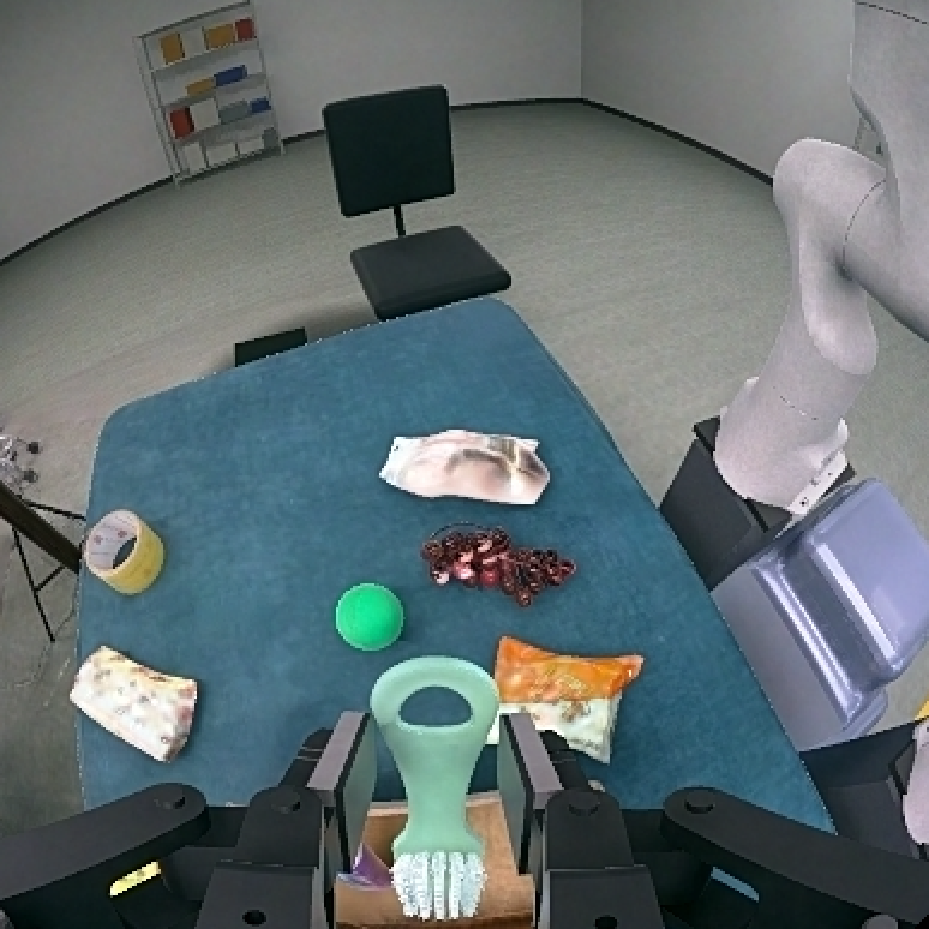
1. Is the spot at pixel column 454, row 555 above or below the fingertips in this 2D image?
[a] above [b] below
[a] above
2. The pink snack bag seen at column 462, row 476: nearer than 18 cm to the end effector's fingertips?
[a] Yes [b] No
[b] No
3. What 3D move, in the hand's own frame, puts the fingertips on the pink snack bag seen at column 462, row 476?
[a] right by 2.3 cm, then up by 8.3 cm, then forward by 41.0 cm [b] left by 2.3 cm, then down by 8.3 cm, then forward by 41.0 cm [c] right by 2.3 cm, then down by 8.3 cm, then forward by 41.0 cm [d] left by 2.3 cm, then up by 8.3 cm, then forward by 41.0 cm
[a] right by 2.3 cm, then up by 8.3 cm, then forward by 41.0 cm
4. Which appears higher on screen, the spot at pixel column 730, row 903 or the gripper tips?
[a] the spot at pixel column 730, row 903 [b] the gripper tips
[b] the gripper tips
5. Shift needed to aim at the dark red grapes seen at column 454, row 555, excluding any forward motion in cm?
right by 1.3 cm, then up by 0.7 cm
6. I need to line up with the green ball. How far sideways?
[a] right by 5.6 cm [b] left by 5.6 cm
[b] left by 5.6 cm
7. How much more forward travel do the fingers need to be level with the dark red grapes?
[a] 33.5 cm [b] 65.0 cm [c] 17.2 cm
[a] 33.5 cm
